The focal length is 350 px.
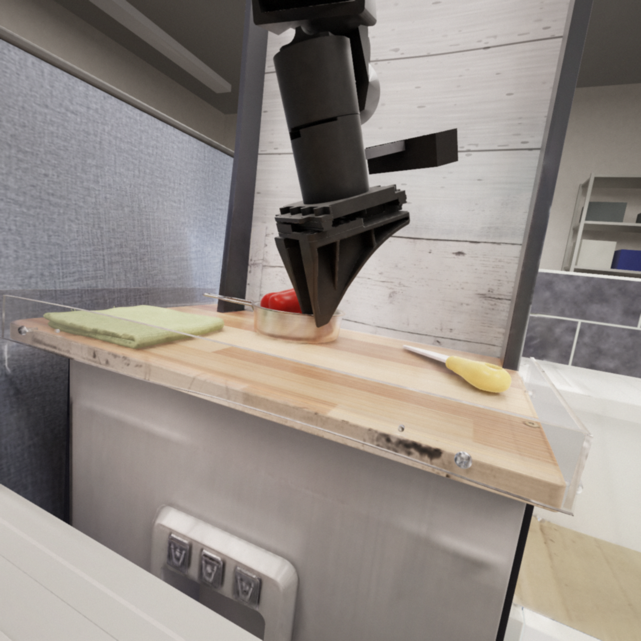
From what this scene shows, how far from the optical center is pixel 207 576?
0.769 ft

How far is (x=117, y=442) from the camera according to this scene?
0.917 feet

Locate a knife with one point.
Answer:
[483, 374]

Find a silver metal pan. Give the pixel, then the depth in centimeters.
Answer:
(272, 323), 33.3 centimeters

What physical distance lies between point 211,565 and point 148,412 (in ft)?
0.36

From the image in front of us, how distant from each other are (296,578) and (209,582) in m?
0.06

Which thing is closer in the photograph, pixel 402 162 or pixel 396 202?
pixel 396 202

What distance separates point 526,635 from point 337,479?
0.469 feet

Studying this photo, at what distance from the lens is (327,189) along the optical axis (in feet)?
0.89

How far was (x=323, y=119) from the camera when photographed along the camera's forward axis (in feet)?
0.85

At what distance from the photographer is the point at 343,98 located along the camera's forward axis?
25.1 cm

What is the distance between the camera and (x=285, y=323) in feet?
1.08

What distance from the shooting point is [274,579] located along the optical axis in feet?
0.70

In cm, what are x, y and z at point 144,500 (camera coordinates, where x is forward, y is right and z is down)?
(27.3, -13.5, 13.8)

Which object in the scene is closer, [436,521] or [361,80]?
[436,521]

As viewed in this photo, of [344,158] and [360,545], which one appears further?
[344,158]

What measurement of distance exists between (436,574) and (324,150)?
275mm

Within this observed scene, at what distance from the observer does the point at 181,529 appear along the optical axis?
24.5 cm

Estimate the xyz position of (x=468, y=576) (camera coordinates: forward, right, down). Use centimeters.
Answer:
(17.8, 7.5, 12.9)
